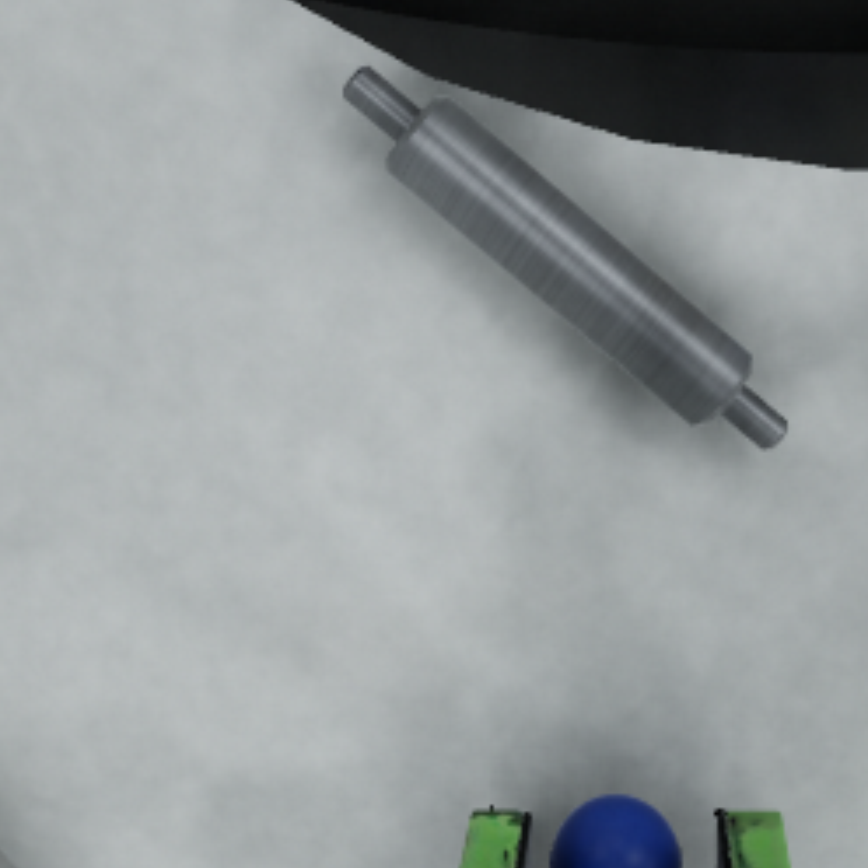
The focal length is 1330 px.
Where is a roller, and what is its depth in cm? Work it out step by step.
Location: (638, 323)
Endpoints: (350, 77), (783, 438)
Size in pixels = sqrt((783 - 350)^2 + (438 - 77)^2) = 564 px
Physical size: about 6.9 cm
Distance from the camera = focal length * physical size / size in pixels = 1330 * 6.9 / 564 = 16.3 cm
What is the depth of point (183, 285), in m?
0.172
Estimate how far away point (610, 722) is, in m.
0.189
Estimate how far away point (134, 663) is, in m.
0.187
